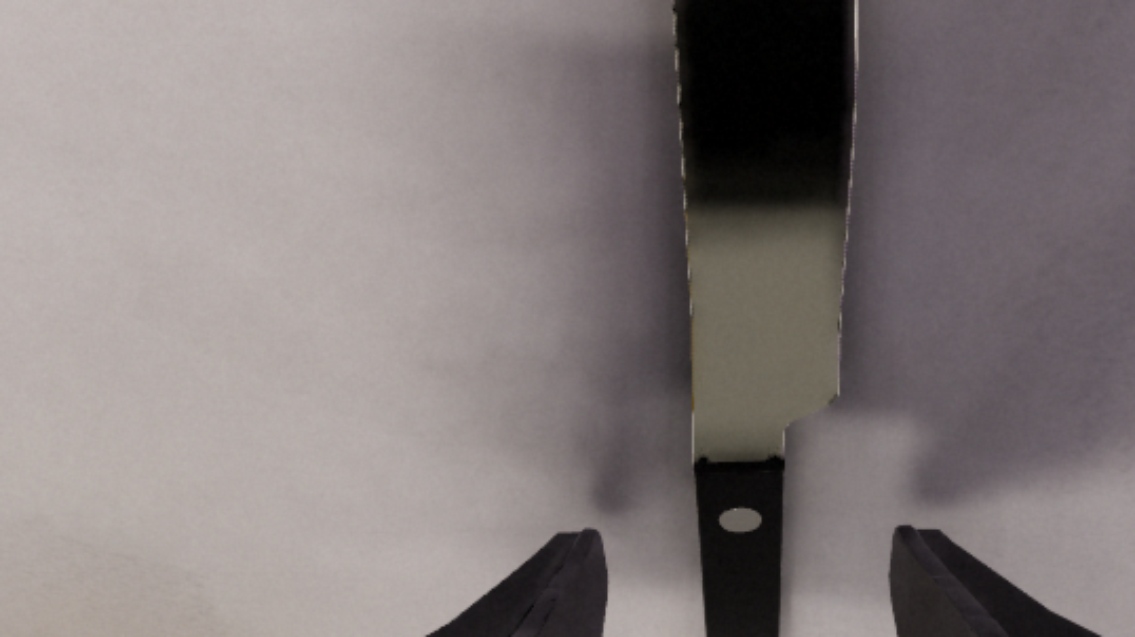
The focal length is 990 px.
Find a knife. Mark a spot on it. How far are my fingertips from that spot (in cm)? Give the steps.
Where the fingertips would meet: at (747, 522), depth ≈ 14.0 cm
Knife: at (775, 281), depth ≈ 11.6 cm
Forward = object depth - fingertip depth = 11.6 - 14.0 = -2.4 cm
Right of the fingertips ≈ 0.2 cm
Down from the fingertips ≈ -3.3 cm
Distance = √(forward² + right² + down²) = √((-2.4)² + 0.2² + (-3.3)²) = 4.1 cm
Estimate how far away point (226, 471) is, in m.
0.15
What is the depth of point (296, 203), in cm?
11.3
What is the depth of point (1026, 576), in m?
0.17
